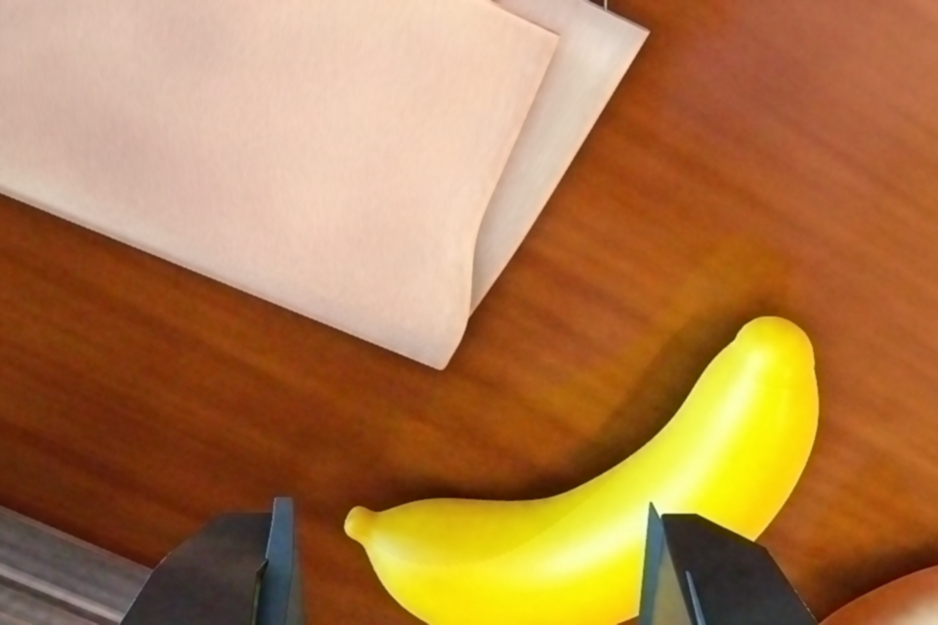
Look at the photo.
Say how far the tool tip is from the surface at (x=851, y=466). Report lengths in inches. 4.0 in.
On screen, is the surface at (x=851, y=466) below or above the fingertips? Above.
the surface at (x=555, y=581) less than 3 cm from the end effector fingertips No.
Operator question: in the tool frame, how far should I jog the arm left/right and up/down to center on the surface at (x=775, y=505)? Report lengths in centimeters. 4.9 cm right, then 2.1 cm down.
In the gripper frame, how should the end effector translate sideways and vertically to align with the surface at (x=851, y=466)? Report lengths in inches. 2.8 in right, then 1.3 in down.
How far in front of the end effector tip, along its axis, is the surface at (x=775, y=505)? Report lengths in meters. 0.039 m.
